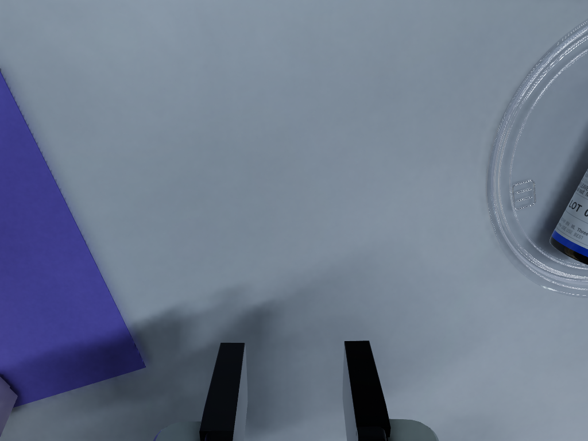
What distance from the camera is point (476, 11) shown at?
0.192m

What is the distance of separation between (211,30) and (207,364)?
13.6 centimetres

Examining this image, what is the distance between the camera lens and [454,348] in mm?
247

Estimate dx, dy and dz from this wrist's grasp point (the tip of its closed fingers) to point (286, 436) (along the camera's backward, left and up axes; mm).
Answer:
(-94, 4, -56)

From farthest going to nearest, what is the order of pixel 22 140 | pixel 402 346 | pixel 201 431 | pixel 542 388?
pixel 542 388
pixel 402 346
pixel 22 140
pixel 201 431

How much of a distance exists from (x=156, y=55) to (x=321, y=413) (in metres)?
0.170

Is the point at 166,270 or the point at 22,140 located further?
the point at 166,270

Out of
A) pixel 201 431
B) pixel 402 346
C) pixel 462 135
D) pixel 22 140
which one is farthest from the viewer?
pixel 402 346

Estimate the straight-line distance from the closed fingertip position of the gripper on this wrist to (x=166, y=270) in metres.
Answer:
0.078

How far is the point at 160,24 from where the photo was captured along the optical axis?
17.9 cm

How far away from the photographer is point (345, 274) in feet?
0.737

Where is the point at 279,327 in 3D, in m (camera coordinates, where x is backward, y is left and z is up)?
(-0.230, 0.006, -0.045)

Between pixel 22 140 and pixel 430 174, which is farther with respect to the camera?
pixel 430 174

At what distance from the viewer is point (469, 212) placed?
221 mm

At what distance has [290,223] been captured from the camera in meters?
0.213

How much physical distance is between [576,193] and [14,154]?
0.685ft

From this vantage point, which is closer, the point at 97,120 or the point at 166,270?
the point at 97,120

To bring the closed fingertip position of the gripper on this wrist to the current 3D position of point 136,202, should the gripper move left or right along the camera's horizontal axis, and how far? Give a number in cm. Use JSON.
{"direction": "left", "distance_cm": 5.9}

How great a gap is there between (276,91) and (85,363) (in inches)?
5.26

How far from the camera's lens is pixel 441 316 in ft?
0.784

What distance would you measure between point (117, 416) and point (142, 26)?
0.162m

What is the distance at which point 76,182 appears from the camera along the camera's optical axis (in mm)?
195

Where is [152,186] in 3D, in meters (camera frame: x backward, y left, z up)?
(-0.200, 0.052, 0.013)

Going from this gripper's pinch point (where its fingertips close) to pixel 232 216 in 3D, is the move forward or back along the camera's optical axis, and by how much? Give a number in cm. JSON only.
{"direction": "forward", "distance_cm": 4.9}

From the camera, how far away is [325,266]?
22.2 centimetres

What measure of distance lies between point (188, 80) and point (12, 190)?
7.3 cm

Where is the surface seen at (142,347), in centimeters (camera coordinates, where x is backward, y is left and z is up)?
(-22.5, 6.3, -5.2)
